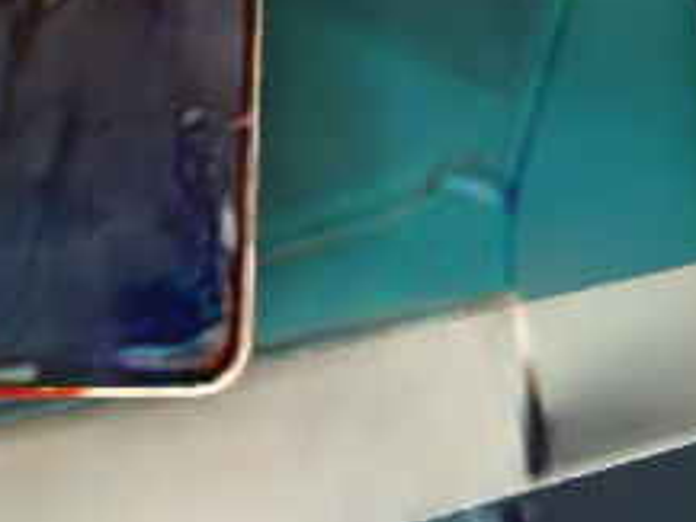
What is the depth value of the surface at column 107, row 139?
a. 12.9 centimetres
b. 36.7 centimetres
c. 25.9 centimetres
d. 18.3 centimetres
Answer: c
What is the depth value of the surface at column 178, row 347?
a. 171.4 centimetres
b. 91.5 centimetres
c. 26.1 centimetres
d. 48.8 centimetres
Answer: c
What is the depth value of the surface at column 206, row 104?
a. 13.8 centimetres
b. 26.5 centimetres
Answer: b
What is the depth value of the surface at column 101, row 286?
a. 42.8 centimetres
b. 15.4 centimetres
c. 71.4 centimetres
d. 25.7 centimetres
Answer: d
